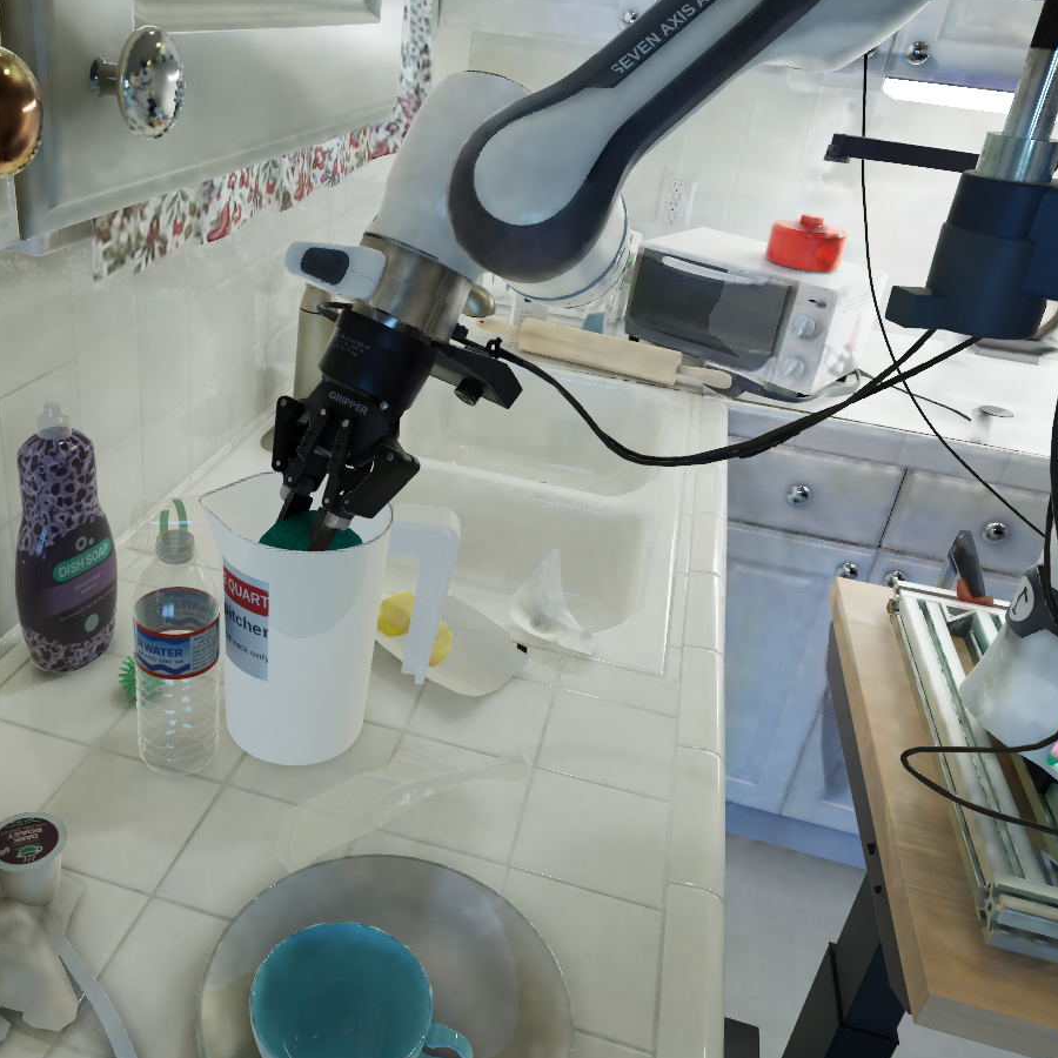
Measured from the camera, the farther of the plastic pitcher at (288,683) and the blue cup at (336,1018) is the plastic pitcher.
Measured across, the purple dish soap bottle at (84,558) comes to eight centimetres.
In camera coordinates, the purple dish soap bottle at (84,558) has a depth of eighty-four centimetres.
